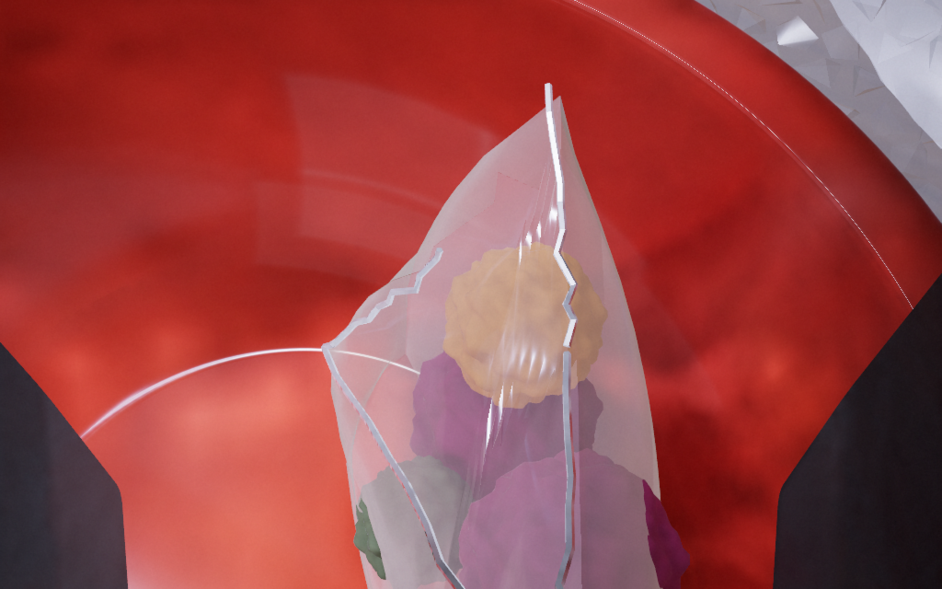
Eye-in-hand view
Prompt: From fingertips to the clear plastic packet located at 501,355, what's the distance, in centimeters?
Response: 1.8 centimeters

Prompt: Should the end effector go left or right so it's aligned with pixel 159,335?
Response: left

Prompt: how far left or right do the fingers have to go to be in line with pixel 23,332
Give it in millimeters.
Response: left 62 millimeters

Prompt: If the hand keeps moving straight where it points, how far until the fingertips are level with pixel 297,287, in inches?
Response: 2.9 inches

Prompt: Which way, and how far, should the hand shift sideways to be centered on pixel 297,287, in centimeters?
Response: left 2.4 centimeters

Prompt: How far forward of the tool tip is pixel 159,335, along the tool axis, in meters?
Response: 0.070 meters

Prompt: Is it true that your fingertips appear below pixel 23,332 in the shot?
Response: yes

